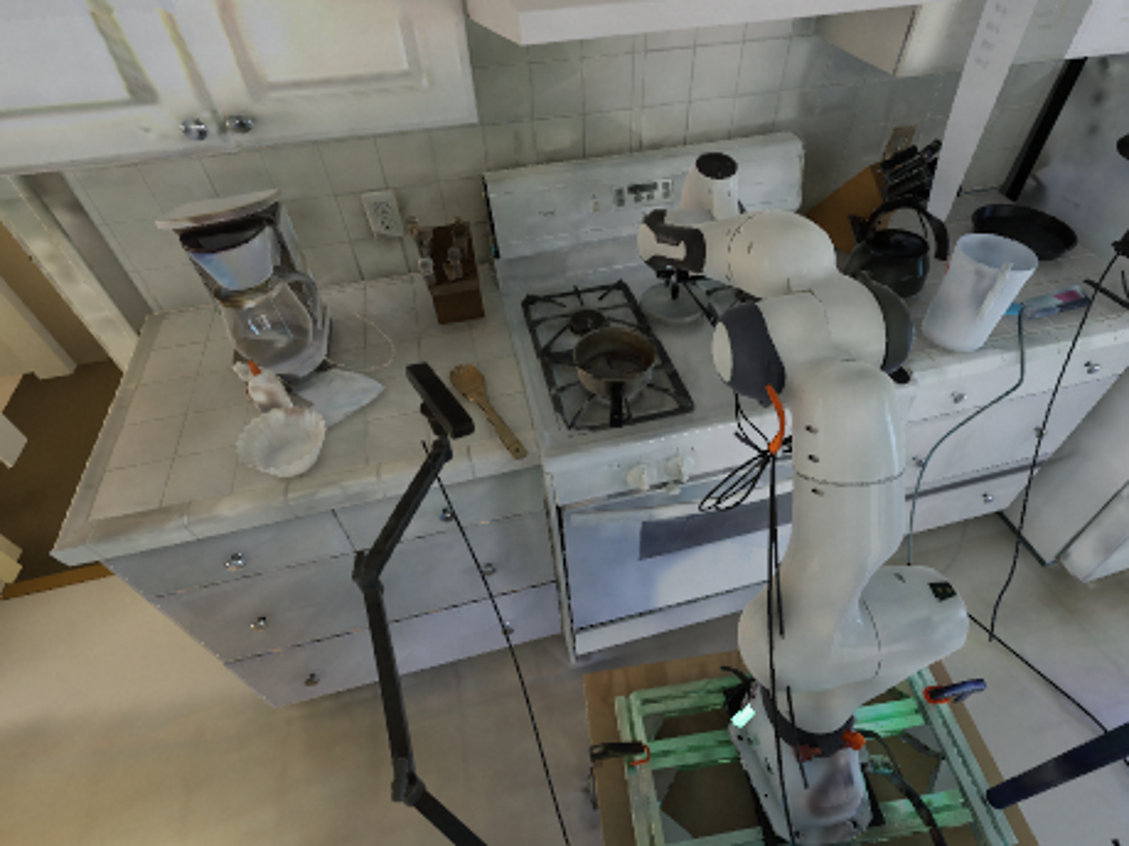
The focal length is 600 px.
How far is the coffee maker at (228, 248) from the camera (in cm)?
103.6
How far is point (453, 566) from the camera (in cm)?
130.1
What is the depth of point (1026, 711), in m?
1.636
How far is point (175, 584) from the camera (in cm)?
110.1
